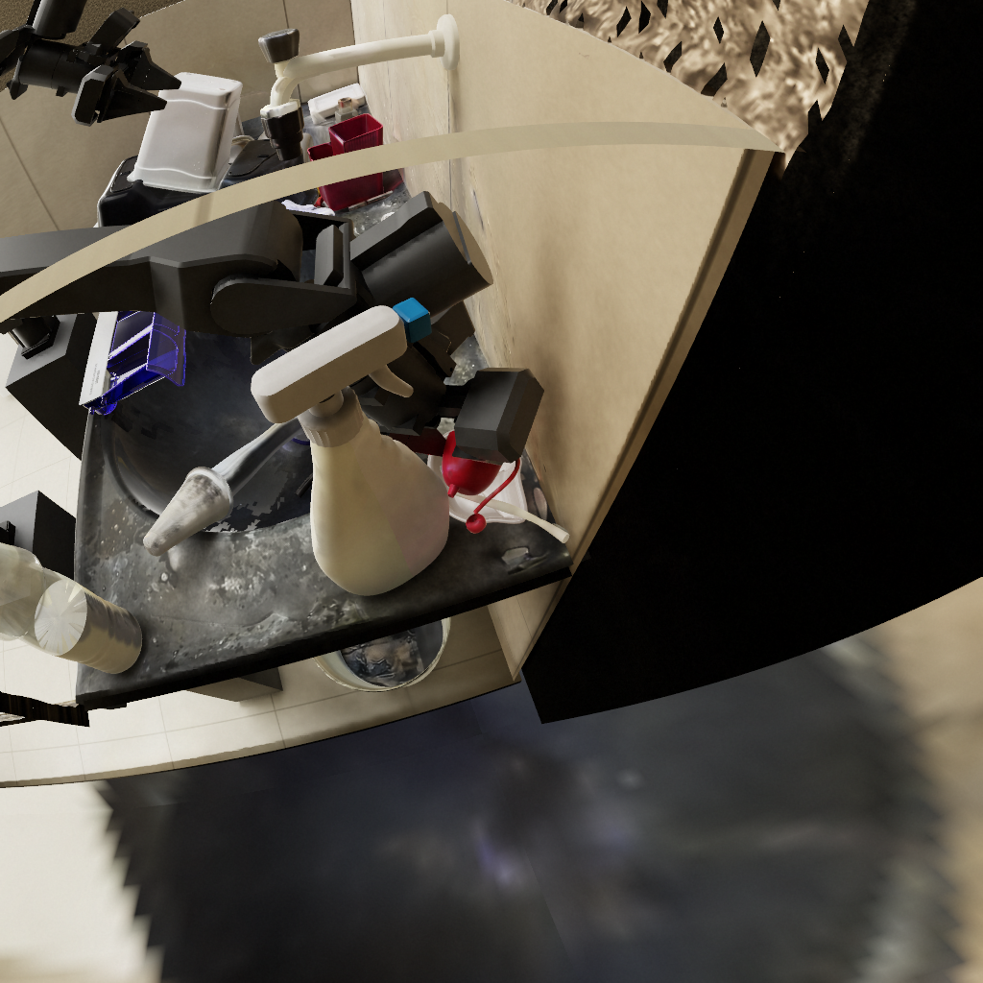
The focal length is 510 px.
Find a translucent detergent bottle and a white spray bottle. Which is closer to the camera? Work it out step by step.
Translucent detergent bottle: at (69, 609), depth ≈ 28.8 cm
White spray bottle: at (400, 508), depth ≈ 32.6 cm
Comparison: 28.8 < 32.6
Closer to the camera: translucent detergent bottle
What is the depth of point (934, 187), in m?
0.080
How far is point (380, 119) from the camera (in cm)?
74.7
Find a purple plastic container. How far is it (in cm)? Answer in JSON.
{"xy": [139, 366], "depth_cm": 52.6}
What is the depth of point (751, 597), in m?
0.227
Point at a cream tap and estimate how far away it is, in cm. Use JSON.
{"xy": [282, 119], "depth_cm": 30.2}
